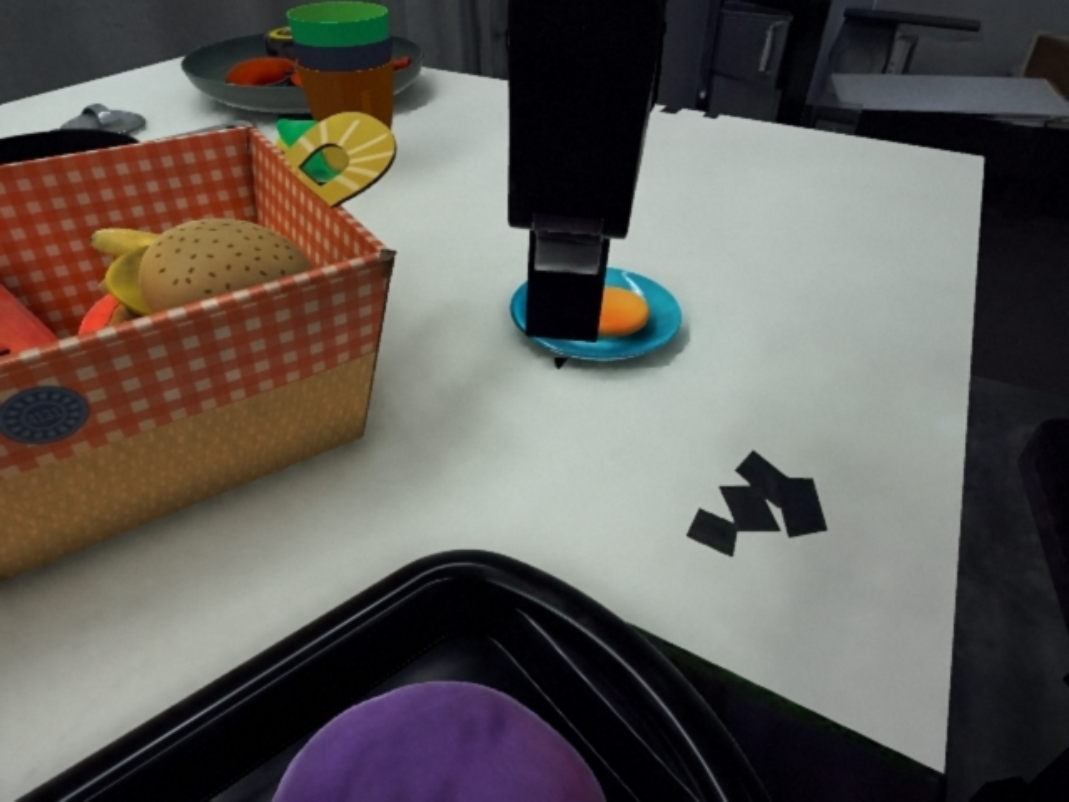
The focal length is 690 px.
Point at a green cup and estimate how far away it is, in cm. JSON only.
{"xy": [369, 27], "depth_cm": 52.2}
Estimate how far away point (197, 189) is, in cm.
36.5
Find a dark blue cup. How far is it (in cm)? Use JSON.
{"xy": [334, 57], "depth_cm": 52.4}
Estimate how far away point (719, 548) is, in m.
0.279
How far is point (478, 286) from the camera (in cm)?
43.9
